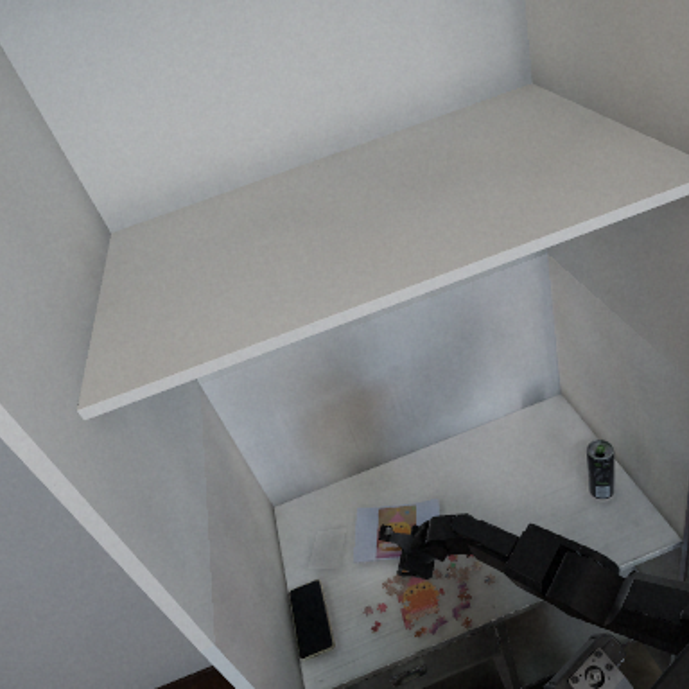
**How wide does the hand have to open to take the black smartphone?**
8 cm

**Find the distance between the translucent plastic sheet at 332,553 and the camera.**
147 cm

**How long is the black smartphone, as best you can tell?**
16 cm

**Estimate how far from the lens the black smartphone is.**
131 cm

